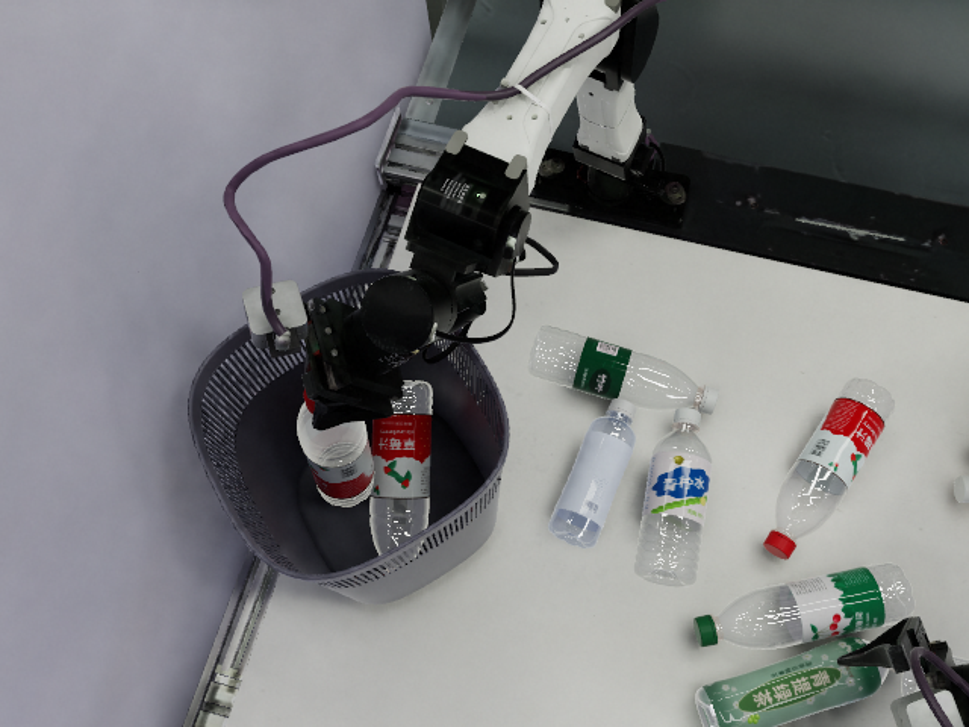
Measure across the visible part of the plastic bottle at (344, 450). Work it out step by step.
Real size ≈ 6.0 cm
Edge pixels: (307, 458), (369, 445)
Size in pixels = sqrt((369 - 307)^2 + (458 - 445)^2) = 63 px
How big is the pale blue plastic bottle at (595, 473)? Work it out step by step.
Real size ≈ 16.3 cm
Edge pixels: (568, 543), (622, 409)
Size in pixels = sqrt((622 - 568)^2 + (543 - 409)^2) = 144 px
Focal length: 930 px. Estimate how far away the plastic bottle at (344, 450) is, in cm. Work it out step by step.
Depth = focal length * real size / size in pixels = 930 * 6.0 / 63 = 88.6 cm
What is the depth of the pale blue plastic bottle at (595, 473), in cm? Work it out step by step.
Depth = focal length * real size / size in pixels = 930 * 16.3 / 144 = 105.3 cm
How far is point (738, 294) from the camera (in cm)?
117.4
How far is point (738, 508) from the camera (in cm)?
106.8
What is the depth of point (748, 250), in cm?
119.6
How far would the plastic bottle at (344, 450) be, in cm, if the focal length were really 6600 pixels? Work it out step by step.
Depth = focal length * real size / size in pixels = 6600 * 6.0 / 63 = 628.6 cm
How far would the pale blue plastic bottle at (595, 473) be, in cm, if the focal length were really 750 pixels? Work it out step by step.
Depth = focal length * real size / size in pixels = 750 * 16.3 / 144 = 84.9 cm
